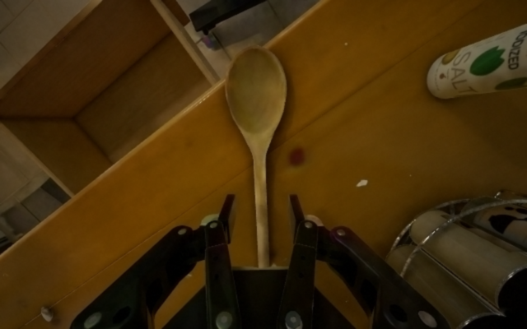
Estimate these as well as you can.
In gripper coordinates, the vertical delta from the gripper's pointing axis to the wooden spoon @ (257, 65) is 113 mm up.
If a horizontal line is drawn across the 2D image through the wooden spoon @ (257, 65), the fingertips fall below it.
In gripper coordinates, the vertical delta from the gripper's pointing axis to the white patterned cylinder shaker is 102 mm up.
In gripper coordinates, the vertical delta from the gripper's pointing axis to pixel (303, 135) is 50 mm up.
